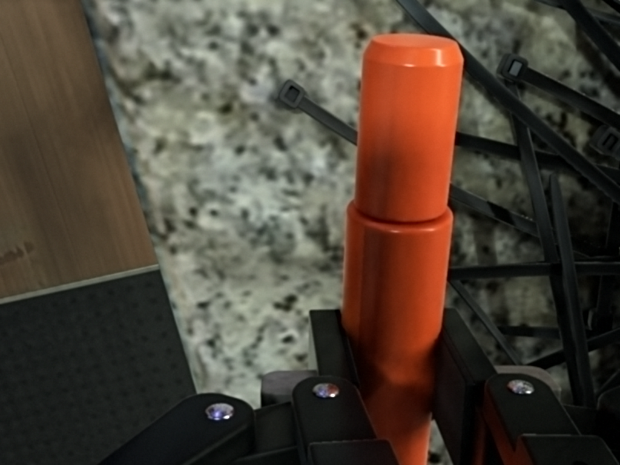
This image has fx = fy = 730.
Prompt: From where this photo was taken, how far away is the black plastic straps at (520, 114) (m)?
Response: 0.219 m.

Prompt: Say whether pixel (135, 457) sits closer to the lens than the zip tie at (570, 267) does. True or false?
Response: True.

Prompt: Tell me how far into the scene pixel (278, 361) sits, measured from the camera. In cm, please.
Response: 25.7 cm.

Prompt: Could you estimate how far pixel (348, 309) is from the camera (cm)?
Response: 15.5 cm.

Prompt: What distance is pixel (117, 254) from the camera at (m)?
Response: 1.140 m.

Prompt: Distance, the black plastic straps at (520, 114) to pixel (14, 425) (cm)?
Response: 121.0 cm.

